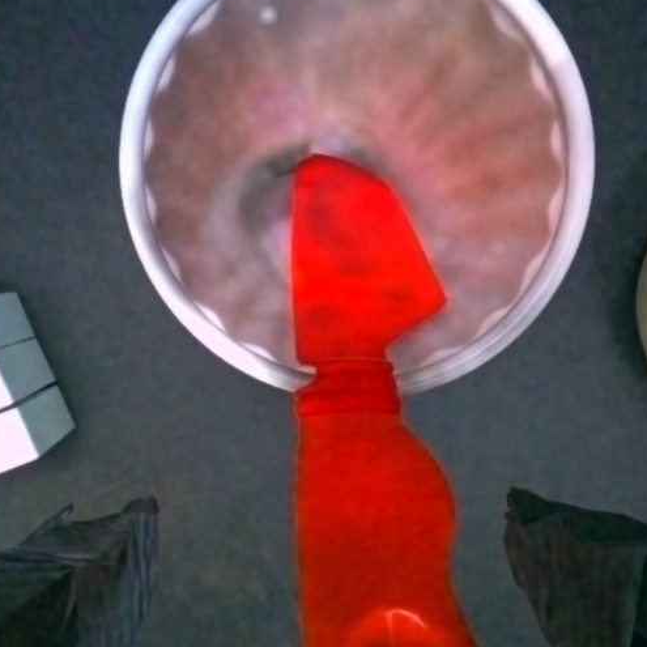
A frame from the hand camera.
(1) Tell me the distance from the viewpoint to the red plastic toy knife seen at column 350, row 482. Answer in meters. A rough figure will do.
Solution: Around 0.09 m.
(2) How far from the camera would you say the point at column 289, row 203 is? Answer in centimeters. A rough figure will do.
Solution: 21 cm from the camera.
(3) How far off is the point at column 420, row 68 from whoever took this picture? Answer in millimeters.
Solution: Looks like 140 mm.
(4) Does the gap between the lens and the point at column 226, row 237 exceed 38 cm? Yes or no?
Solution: No
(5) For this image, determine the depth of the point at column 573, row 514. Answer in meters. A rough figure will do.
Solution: 0.07 m from the camera.
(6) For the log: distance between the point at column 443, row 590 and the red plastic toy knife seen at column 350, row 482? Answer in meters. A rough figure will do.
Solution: About 0.02 m, straight-line.
